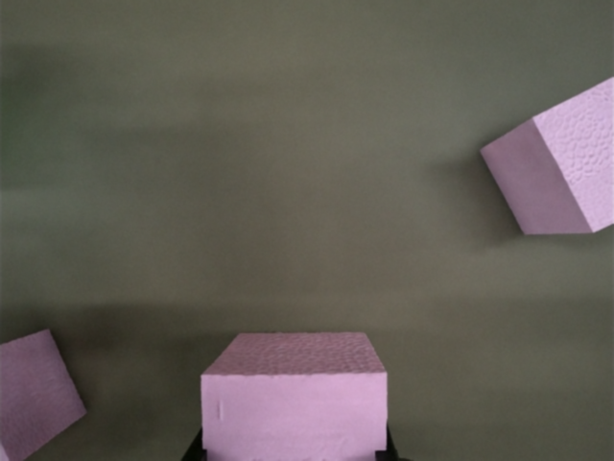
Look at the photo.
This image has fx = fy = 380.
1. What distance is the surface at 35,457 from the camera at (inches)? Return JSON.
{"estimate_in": 9.6}
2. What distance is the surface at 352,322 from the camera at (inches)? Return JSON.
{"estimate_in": 9.4}
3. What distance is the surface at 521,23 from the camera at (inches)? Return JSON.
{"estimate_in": 9.3}
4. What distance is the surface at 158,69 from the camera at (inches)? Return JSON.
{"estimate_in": 9.7}
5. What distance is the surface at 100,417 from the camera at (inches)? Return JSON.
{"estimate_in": 9.5}
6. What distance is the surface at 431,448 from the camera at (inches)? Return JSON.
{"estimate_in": 9.2}
